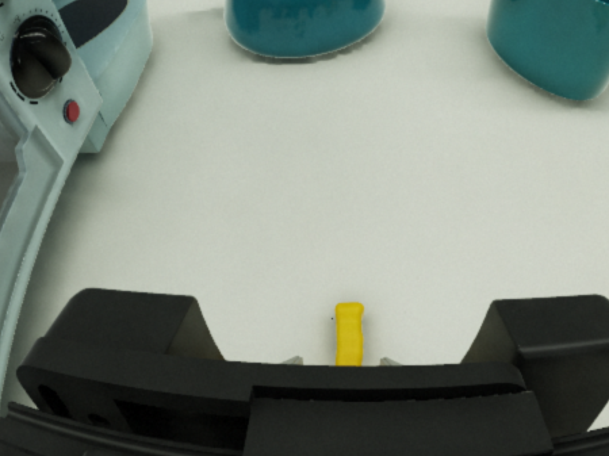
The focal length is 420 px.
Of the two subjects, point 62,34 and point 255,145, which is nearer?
point 62,34

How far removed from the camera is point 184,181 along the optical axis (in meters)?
0.223

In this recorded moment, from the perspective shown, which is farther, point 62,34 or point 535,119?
point 535,119

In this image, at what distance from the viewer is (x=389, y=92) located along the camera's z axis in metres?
0.245

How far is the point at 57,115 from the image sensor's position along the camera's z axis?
0.177 meters

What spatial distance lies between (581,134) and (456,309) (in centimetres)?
15.2

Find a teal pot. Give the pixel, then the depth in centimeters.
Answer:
(548, 0), 18.4 centimeters

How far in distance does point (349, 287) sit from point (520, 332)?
0.144 meters

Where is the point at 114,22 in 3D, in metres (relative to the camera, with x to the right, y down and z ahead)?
(-0.130, -0.135, 0.235)

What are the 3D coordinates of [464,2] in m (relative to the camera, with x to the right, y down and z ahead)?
(0.133, -0.192, 0.296)

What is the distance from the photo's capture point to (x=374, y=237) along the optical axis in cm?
19.8

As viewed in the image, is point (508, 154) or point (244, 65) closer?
point (508, 154)

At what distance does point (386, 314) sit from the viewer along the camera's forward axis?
179 mm

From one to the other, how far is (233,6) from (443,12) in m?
0.165

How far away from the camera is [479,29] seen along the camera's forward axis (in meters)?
0.276

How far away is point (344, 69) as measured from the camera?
0.845ft

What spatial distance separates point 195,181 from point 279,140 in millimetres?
53

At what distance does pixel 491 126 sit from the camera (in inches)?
8.93
